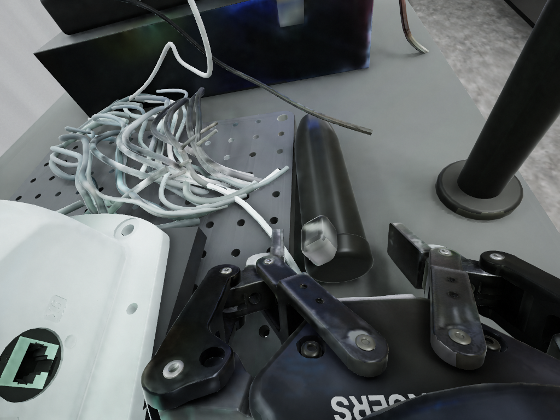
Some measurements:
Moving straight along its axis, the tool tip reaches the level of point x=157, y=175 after 2 in.
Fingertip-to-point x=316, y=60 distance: 10 in.
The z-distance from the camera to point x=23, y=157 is 14 in.
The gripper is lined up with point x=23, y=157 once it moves 15 in left and 1 in up.
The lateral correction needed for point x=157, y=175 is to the left.
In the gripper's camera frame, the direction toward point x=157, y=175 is up.
